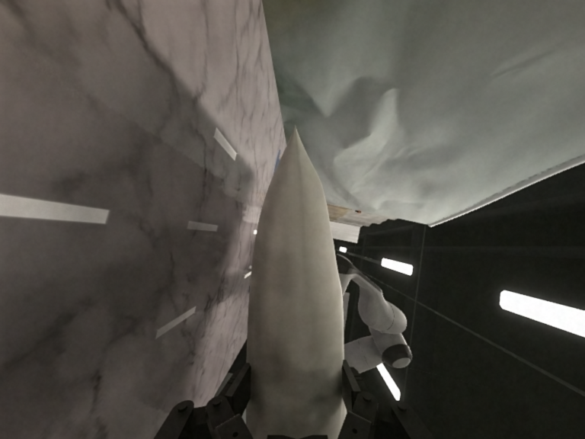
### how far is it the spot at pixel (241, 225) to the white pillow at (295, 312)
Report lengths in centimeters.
It's about 25.3 cm.

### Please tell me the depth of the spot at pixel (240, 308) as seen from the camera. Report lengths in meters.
It's roughly 0.457 m from the lens.

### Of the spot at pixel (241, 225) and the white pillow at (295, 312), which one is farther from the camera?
The farther one is the spot at pixel (241, 225).

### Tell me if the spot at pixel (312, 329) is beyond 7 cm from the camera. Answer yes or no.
Yes.

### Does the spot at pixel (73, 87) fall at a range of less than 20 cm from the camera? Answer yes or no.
Yes.

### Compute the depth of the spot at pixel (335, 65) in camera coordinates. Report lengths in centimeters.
That's 53.4 cm.

